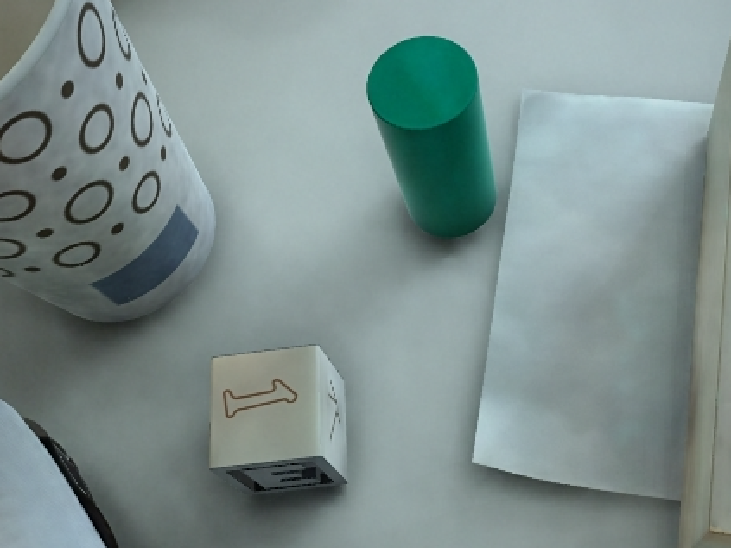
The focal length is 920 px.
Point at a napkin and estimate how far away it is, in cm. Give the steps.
Position in the image: (576, 419)
Endpoints: (497, 277), (694, 302)
Span in the image = sqrt((694 - 497)^2 + (302 - 277)^2) = 199 px
Actual span ≈ 5.7 cm
Depth = focal length * actual span / span in the image = 920 * 5.7 / 199 = 26.4 cm
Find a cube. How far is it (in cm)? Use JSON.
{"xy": [277, 422], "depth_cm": 23.5}
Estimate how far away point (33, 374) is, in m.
0.283
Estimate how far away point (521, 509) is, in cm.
25.1
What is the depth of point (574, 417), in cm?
25.3
